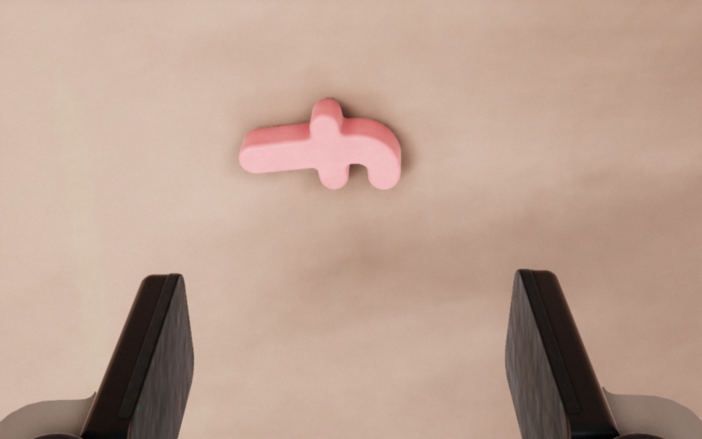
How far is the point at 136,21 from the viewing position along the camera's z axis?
160mm

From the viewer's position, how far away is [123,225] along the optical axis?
0.190 metres

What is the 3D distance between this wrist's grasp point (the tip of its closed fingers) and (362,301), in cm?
6.2

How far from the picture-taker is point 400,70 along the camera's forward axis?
16.3 centimetres

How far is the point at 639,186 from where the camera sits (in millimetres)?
177

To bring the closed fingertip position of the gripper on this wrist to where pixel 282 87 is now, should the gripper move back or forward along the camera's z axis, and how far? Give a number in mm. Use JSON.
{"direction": "forward", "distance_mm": 29}

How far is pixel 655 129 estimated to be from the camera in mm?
168

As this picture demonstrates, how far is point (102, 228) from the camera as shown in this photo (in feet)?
0.626

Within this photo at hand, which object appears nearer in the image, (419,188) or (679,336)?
(419,188)

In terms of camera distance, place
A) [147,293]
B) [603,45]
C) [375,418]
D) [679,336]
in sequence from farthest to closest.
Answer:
[375,418]
[679,336]
[603,45]
[147,293]

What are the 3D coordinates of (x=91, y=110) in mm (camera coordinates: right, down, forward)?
(-57, -24, 172)

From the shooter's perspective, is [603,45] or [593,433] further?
[603,45]

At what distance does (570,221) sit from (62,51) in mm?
118

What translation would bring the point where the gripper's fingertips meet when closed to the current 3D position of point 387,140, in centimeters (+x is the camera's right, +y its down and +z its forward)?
(0.8, -3.1, 2.7)

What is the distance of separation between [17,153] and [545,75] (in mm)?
118

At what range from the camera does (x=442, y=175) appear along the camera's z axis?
0.583 feet

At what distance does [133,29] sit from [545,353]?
10.5cm

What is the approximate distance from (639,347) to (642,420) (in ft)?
0.359

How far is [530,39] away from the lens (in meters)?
0.158

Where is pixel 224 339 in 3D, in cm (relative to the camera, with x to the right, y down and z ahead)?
(-3.4, 3.2, 21.0)

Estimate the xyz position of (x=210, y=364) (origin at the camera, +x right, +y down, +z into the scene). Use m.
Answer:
(-0.038, 0.040, 0.216)

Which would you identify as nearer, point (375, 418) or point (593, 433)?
point (593, 433)

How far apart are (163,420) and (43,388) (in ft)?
0.412

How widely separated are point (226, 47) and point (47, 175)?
0.055 meters

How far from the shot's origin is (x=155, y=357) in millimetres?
111

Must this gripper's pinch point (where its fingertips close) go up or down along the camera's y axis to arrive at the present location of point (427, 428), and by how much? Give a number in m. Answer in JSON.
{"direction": "down", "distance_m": 0.045}

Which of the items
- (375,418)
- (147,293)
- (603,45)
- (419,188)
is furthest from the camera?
(375,418)
